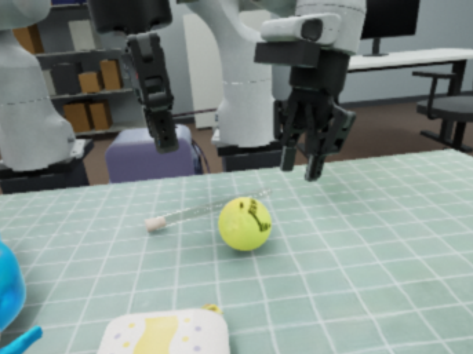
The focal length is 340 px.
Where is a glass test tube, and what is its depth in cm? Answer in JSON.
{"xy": [163, 222], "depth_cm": 49.4}
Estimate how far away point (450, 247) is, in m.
0.413
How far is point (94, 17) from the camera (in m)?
0.308
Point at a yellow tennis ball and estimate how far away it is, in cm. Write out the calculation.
Position in the image: (237, 221)
Edge pixels: (217, 223), (271, 223)
Span in the image = 271 - 217 = 54 px
True span ≈ 6.5 cm
Depth = focal length · true span / span in the image = 340 · 6.5 / 54 = 40.9 cm
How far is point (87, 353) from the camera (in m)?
0.310
